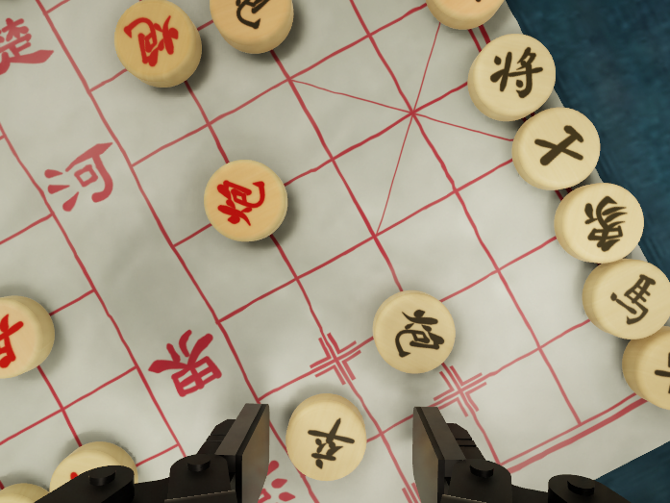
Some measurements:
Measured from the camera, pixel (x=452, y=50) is 0.156 m away.
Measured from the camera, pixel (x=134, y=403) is 0.161 m away.
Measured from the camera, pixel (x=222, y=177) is 0.149 m away.
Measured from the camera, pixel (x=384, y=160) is 0.157 m away.
